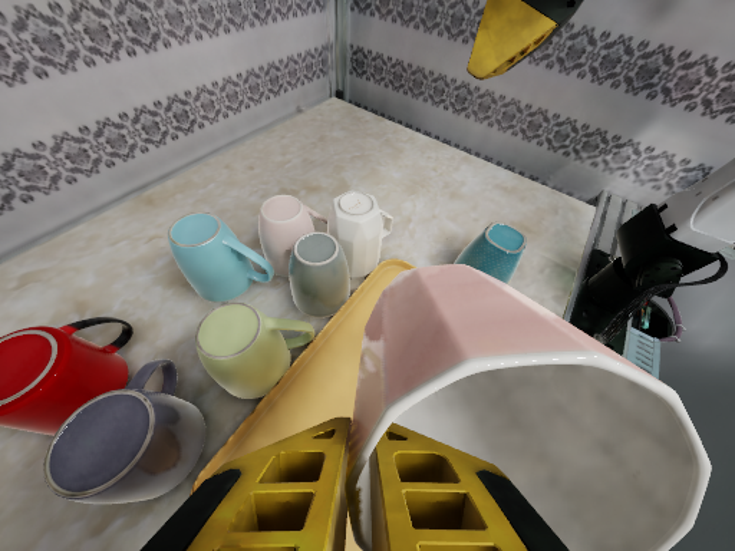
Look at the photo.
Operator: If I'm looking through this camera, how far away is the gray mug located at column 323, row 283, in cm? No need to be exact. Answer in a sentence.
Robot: The gray mug located at column 323, row 283 sits about 33 centimeters away.
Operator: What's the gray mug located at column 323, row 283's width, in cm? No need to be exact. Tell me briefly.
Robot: About 7 centimeters.
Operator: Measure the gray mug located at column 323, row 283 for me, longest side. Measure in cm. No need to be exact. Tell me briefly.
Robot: Maybe 11 centimeters.
